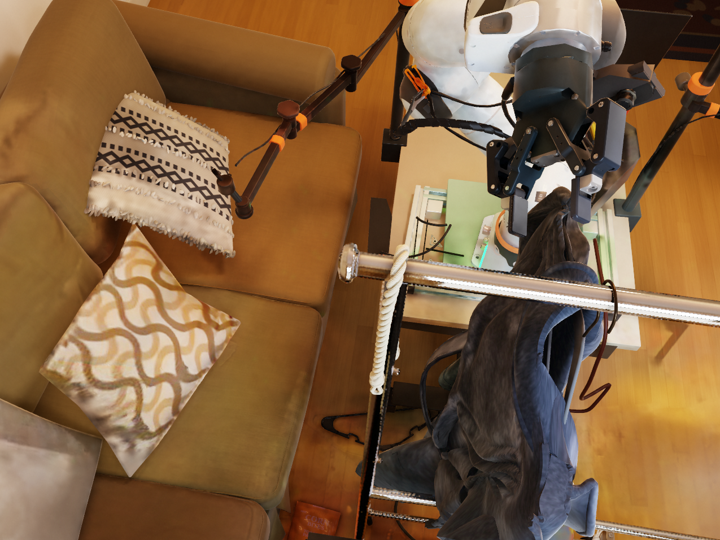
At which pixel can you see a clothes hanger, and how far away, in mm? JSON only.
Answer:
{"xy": [577, 335], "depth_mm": 634}

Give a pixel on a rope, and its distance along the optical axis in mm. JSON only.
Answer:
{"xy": [397, 269], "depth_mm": 546}

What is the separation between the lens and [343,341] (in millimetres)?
2343

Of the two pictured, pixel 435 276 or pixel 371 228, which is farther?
pixel 371 228

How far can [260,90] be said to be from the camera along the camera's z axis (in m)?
2.183

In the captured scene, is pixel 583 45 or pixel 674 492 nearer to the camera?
pixel 583 45

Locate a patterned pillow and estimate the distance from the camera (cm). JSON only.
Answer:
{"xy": [141, 344], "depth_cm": 157.1}

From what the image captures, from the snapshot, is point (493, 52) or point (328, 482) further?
point (328, 482)

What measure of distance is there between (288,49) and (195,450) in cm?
124.1

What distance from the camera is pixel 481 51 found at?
0.657m

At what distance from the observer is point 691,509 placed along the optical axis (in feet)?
6.783

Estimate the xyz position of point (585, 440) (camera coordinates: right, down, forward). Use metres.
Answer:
(0.737, 0.557, 2.175)

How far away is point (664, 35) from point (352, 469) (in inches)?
60.07

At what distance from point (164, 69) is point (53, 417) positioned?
1191 millimetres

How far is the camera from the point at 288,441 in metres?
1.708

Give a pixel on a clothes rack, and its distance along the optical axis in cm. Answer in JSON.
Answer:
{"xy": [592, 292], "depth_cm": 54.9}

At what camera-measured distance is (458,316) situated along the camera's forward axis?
158.6 cm

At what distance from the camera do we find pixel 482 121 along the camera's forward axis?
1.220 meters

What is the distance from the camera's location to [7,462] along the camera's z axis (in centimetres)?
143.7

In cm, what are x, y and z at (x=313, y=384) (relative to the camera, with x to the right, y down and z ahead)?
(-15.9, 39.0, 225.4)

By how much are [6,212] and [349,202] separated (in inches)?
39.28

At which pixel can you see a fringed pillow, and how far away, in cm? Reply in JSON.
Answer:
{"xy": [166, 155], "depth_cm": 189.4}
